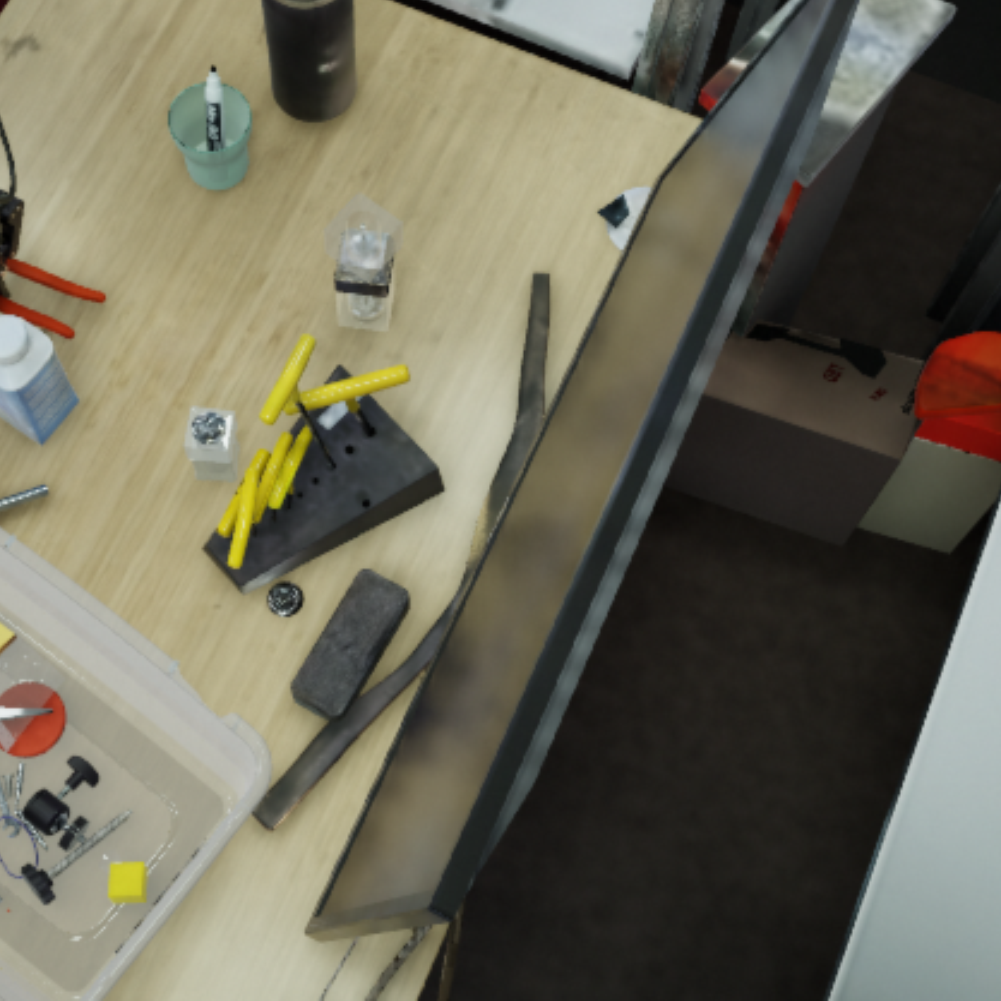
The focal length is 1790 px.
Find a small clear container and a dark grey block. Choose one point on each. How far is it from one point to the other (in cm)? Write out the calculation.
Small clear container: at (212, 430), depth ≈ 149.0 cm
Dark grey block: at (342, 658), depth ≈ 146.7 cm
Offset in the image plane ≈ 21.7 cm
Depth offset = 149.0 − 146.7 = 2.3 cm
Straight-line distance = √(offset in the image plane² + depth offset²) = √(21.7² + 2.3²) = 21.8 cm
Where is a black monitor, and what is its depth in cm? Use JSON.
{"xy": [550, 471], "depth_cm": 133.9}
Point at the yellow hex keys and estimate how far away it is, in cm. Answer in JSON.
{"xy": [322, 397], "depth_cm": 143.1}
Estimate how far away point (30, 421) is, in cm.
152.5
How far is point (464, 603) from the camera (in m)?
1.421
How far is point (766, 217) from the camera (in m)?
1.169
